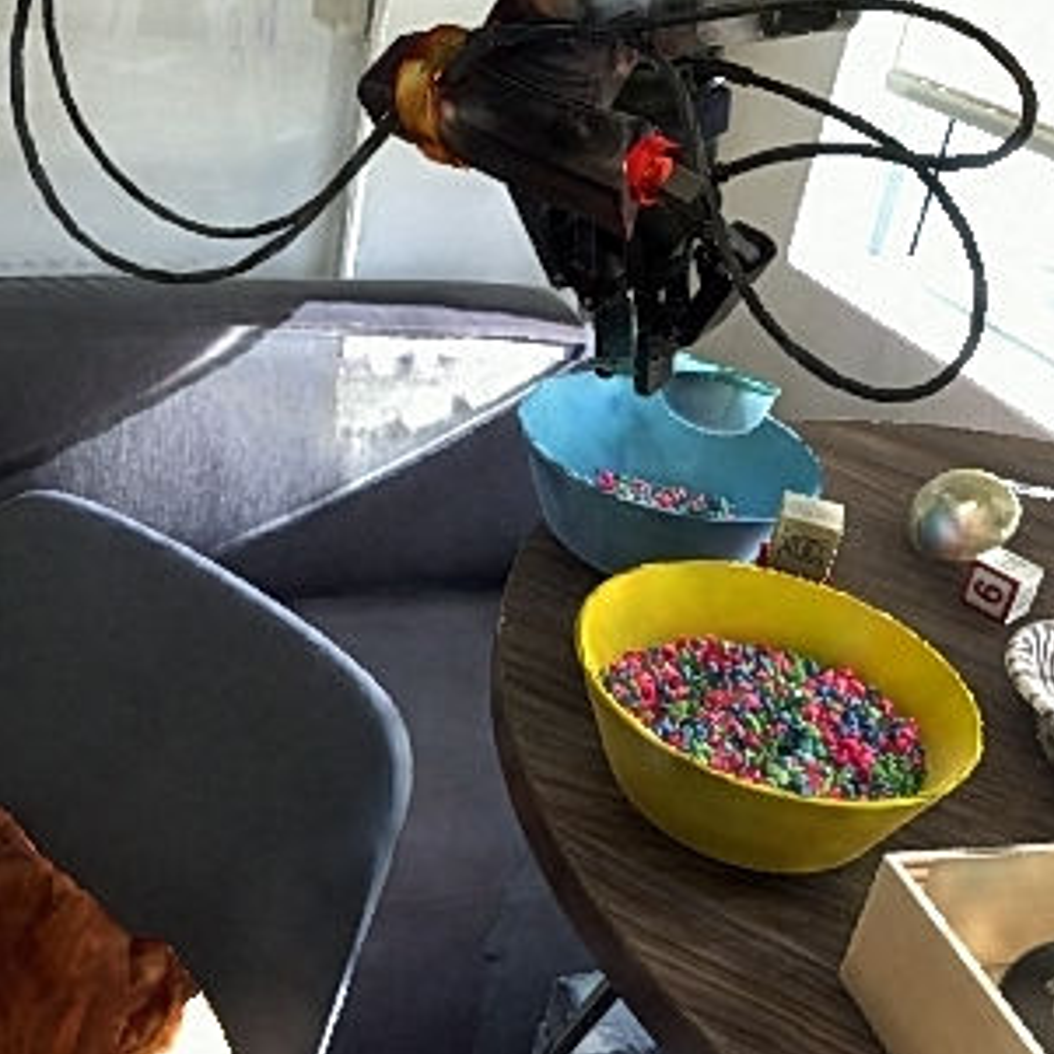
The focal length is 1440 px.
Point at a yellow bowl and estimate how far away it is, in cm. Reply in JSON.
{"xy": [884, 653], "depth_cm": 67.3}
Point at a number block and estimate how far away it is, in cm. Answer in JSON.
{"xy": [1013, 579], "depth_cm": 80.6}
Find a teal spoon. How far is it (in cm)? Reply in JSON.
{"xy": [716, 407], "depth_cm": 73.0}
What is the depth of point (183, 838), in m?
1.156
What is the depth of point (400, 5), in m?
2.040
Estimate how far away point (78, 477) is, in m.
1.793
